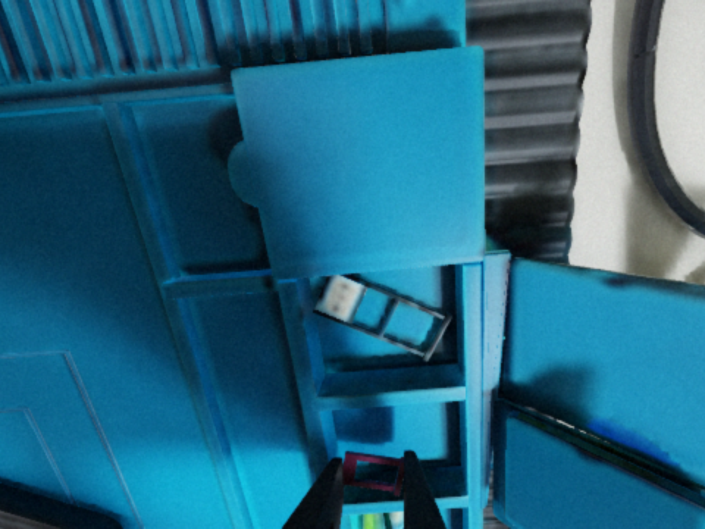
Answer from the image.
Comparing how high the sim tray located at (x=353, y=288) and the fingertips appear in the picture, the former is higher.
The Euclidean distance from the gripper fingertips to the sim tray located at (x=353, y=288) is 5.7 cm.
